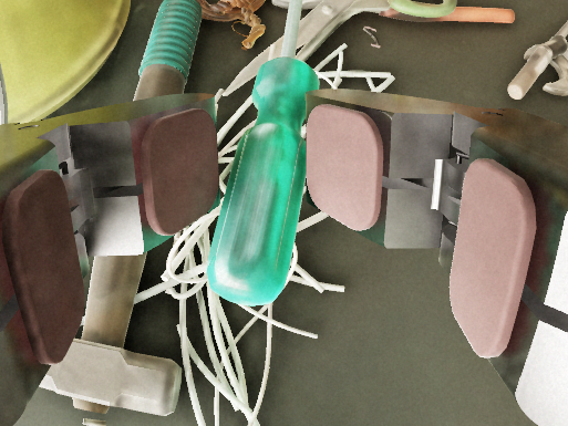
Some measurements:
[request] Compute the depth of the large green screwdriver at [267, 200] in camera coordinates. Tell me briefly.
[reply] 132 millimeters.
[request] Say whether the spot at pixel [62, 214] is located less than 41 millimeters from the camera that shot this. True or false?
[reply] False
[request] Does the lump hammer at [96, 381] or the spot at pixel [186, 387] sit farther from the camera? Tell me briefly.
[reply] The farther one is the spot at pixel [186, 387].
